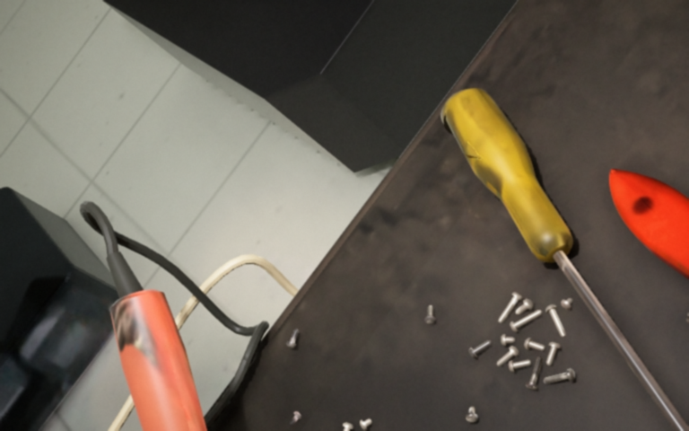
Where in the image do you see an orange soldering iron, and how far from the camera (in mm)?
(153, 350), 488 mm

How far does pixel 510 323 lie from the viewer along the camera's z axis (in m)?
0.501

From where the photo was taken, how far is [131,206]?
1905 millimetres

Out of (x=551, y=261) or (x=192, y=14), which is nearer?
(x=551, y=261)

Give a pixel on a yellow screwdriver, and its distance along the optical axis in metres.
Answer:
(469,126), 0.534 metres

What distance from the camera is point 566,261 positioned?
48.9 cm

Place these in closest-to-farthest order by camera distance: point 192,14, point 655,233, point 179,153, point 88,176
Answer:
point 655,233 < point 192,14 < point 179,153 < point 88,176

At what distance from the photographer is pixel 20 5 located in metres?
2.437

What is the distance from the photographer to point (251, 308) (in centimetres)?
163.8

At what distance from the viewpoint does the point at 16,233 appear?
1.820 metres

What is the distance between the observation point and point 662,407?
44.2 centimetres

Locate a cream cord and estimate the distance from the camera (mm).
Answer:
[213,277], 637 mm

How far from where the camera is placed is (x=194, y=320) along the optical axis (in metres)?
1.696

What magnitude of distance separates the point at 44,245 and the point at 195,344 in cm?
30.1

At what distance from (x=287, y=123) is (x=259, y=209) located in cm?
21.2

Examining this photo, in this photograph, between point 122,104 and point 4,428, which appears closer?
point 4,428

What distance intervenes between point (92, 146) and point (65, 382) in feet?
1.555

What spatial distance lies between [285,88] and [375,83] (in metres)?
0.119

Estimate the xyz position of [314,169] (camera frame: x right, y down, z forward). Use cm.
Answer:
(-4.5, -6.9, 169.0)

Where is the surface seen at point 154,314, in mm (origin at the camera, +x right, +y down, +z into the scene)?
(-83, 44, 495)
